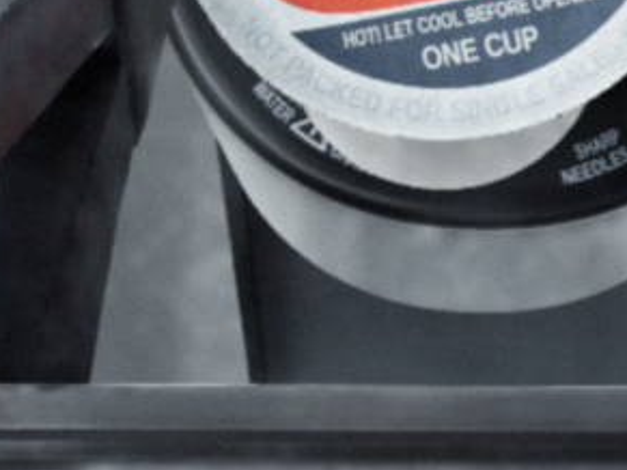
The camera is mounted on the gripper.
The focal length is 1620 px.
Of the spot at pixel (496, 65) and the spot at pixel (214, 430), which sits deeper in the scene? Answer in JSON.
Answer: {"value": "spot at pixel (496, 65)"}
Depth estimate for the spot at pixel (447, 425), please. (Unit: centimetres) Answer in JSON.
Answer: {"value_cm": 8.8}
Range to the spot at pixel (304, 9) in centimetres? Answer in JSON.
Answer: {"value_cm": 14.7}
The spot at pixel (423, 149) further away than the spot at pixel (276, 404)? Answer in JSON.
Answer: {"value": true}
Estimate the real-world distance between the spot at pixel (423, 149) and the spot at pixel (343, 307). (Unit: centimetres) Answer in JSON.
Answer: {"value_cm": 25.7}
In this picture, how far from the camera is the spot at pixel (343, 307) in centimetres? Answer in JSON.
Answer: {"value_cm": 41.9}
